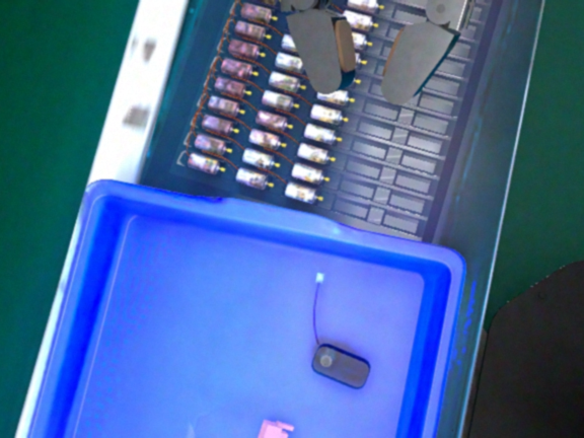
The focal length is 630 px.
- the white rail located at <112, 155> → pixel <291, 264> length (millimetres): 180
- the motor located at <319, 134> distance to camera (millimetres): 500
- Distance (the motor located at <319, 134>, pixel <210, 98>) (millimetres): 94
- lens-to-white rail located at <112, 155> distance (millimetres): 547
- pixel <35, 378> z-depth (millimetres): 475
